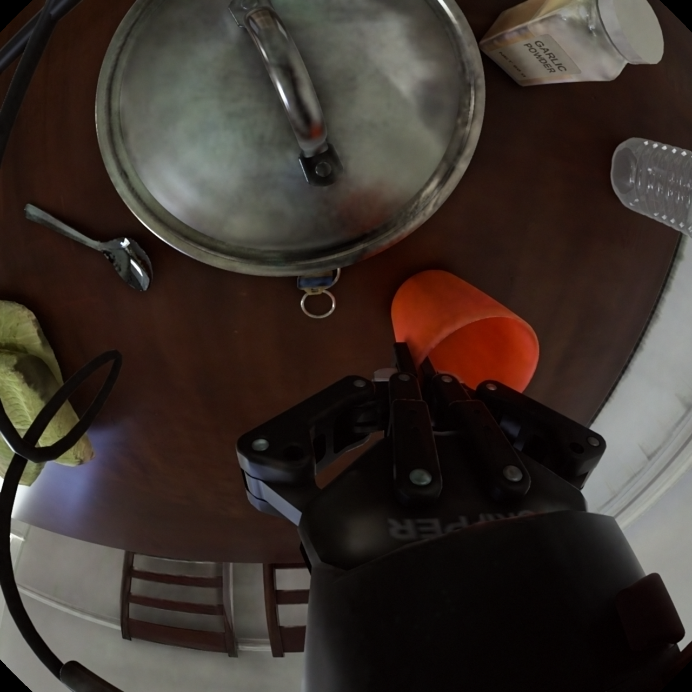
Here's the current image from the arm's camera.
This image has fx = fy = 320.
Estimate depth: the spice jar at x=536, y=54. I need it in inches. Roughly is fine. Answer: 4 in.
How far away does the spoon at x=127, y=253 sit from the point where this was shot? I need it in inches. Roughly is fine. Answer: 7 in.
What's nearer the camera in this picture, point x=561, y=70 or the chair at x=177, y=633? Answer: Point x=561, y=70.
